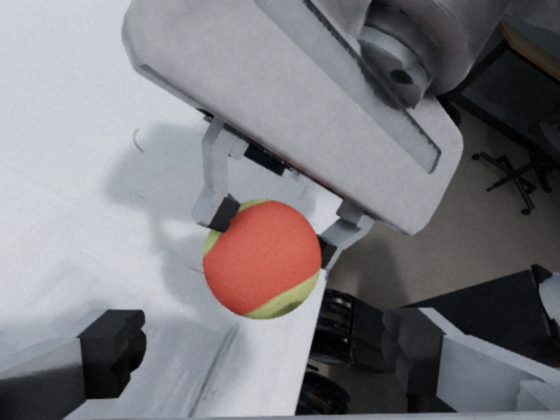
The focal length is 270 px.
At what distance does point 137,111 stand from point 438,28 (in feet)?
1.030

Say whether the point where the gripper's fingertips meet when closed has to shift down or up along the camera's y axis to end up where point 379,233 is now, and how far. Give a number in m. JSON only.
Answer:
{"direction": "down", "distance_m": 0.091}

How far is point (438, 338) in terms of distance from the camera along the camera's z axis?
0.072 metres

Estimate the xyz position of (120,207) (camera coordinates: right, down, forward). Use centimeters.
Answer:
(-15.1, -0.2, 25.1)

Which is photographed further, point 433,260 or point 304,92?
point 433,260

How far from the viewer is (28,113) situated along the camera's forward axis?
0.861ft

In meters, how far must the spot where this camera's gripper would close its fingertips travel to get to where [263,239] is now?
0.043

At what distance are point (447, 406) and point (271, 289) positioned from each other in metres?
0.755

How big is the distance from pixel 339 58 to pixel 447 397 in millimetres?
126

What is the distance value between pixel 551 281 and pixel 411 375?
71.3 cm

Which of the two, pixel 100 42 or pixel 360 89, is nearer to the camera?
pixel 360 89

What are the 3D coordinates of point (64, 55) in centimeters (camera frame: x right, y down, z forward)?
(-25.8, -18.5, 31.6)

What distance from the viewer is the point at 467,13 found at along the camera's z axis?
105 mm

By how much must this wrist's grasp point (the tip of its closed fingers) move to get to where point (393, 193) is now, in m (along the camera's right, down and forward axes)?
(0.072, -0.049, 0.072)

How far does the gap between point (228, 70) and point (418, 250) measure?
167.1 centimetres

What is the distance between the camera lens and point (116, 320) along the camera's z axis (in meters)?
0.075

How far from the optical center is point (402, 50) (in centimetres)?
11.4

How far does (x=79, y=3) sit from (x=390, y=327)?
21.17 inches

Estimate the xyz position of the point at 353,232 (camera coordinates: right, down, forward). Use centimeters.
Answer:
(4.6, 1.4, 17.2)

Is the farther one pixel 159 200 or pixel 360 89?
pixel 159 200

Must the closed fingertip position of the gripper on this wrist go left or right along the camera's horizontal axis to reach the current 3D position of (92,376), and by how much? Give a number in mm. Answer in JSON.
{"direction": "left", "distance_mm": 44}

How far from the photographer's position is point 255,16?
0.311ft

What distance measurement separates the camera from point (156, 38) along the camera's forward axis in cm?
8.3

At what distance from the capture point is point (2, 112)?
0.829 feet

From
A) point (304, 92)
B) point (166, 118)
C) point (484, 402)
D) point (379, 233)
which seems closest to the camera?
point (484, 402)

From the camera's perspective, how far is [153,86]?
13.63 inches

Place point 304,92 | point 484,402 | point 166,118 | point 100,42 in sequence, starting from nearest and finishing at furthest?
point 484,402
point 304,92
point 166,118
point 100,42
